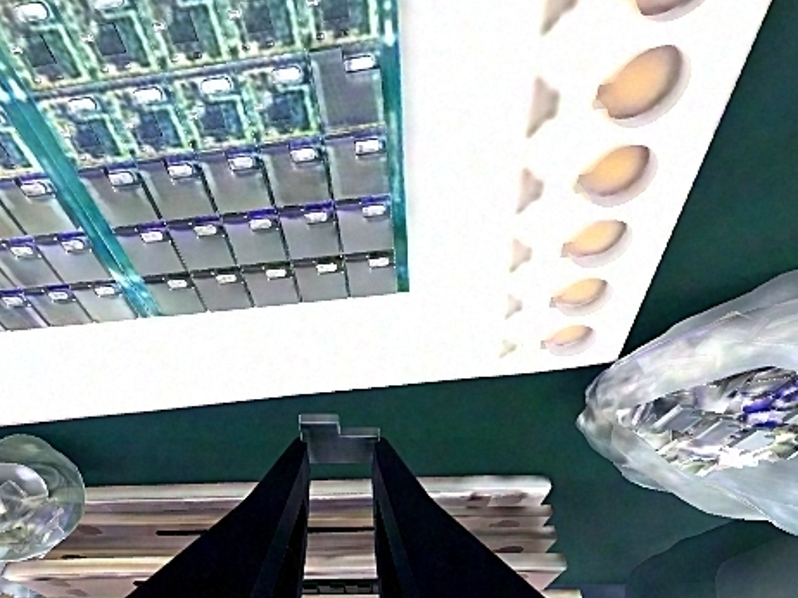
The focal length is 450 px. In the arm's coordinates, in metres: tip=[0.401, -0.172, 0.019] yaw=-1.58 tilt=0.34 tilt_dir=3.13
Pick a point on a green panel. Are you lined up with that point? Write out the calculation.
Green panel: pixel (128, 120)
Spot straight below the gripper: (342, 262)
Offset right in the picture ~ -0.061 m
Offset up in the picture ~ 0.051 m
Picture right, in the arm's axes = (cos(yaw), sin(yaw)) = (cos(-1.58), sin(-1.58)) = (-0.009, -1.000)
Picture up, in the arm's axes = (-sin(yaw), cos(yaw)) = (1.000, -0.009)
Move = offset right * picture right + offset up * picture up = -0.061 * (-0.009, -1.000) + 0.051 * (1.000, -0.009) = (0.052, 0.061) m
Goal = tip + move = (0.401, -0.172) + (0.052, 0.061) = (0.453, -0.111) m
Distance to move = sqrt(0.052**2 + 0.061**2) = 0.080 m
Lined up (within 0.02 m)? 0.080 >= 0.02, so no
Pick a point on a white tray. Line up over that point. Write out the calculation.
White tray: pixel (650, 92)
Spot straight below the gripper: (342, 262)
Offset right in the picture ~ 0.093 m
Offset up in the picture ~ 0.055 m
Picture right, in the arm's axes = (cos(yaw), sin(yaw)) = (cos(-1.58), sin(-1.58)) = (-0.009, -1.000)
Picture up, in the arm's axes = (-sin(yaw), cos(yaw)) = (1.000, -0.009)
Move = offset right * picture right + offset up * picture up = 0.093 * (-0.009, -1.000) + 0.055 * (1.000, -0.009) = (0.054, -0.093) m
Goal = tip + move = (0.401, -0.172) + (0.054, -0.093) = (0.455, -0.265) m
Distance to move = sqrt(0.054**2 + (-0.093)**2) = 0.108 m
Lined up before the move (within 0.02 m)? 0.108 >= 0.02, so no
